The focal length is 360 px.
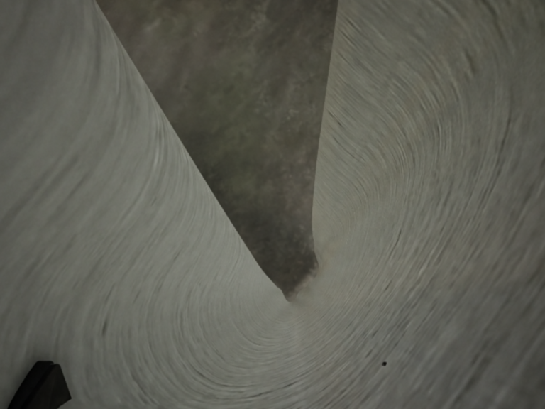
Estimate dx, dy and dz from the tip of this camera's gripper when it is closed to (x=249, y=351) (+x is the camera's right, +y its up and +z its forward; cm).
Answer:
(-0.4, -5.3, 13.8)

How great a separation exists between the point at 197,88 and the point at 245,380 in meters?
1.398

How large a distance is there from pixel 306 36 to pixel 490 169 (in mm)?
1529

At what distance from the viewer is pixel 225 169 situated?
1.339 meters

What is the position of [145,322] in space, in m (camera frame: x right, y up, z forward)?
(-0.045, -0.042, 0.130)

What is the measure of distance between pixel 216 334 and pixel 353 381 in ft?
0.470

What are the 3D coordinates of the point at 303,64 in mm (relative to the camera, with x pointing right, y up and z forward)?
(122, 552, 1435)

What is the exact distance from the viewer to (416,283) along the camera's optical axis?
0.101 meters

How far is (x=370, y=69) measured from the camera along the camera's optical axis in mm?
168

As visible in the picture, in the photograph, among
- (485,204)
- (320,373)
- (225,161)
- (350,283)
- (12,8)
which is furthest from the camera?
(225,161)

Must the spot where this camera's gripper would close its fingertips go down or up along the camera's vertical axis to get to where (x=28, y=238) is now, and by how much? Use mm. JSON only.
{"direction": "up", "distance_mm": 34}

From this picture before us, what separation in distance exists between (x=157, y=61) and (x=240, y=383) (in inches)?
59.74

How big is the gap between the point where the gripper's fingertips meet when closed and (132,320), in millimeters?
48

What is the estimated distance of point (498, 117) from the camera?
0.098 metres

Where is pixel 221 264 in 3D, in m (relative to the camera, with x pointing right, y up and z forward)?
(-0.031, -0.036, 0.217)

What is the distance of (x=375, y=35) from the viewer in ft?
0.486

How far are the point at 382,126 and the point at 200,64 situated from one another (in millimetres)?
1392

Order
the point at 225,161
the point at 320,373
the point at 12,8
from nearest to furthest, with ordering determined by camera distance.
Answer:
the point at 12,8 → the point at 320,373 → the point at 225,161

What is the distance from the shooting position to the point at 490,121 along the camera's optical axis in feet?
0.338

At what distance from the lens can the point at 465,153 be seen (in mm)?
117

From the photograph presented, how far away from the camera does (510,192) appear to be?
0.247 ft

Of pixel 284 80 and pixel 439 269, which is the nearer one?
pixel 439 269

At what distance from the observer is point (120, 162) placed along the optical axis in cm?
7.8

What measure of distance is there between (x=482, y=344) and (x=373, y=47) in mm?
137

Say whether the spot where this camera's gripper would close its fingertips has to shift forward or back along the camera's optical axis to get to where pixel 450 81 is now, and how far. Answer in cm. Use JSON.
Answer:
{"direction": "forward", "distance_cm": 4.0}

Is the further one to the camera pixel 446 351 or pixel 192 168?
pixel 192 168

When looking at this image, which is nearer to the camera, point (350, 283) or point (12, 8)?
point (12, 8)
